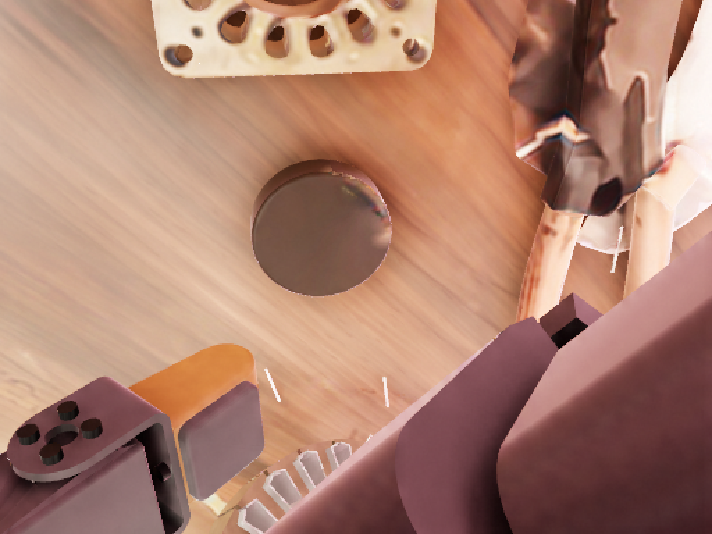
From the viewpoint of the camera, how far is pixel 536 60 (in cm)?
21.3

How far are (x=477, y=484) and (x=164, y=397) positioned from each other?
4.41 inches

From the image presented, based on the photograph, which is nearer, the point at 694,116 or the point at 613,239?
the point at 694,116

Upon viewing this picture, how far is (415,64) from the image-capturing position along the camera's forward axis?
186 mm

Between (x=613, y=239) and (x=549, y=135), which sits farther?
(x=613, y=239)

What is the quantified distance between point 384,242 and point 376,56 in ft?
0.213

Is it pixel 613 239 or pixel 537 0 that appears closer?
pixel 537 0

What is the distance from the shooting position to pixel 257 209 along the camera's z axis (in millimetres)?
213

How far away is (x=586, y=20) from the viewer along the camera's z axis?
0.655 ft

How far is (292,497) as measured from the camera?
0.720 feet

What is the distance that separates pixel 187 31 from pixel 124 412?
9.9 cm

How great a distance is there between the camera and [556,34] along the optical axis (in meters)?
0.210

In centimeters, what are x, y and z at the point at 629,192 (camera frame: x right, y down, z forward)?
(9.6, -2.6, 23.1)

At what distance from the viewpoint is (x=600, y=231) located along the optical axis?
25.2cm

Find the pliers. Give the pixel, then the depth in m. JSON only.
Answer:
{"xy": [586, 173], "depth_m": 0.224}

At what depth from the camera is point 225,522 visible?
8.02 inches

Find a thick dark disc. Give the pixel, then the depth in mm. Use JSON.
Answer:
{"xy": [312, 237], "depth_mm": 218}

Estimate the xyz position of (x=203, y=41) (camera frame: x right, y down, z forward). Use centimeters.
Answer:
(-4.0, -6.0, 17.4)

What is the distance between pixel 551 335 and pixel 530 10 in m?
0.164
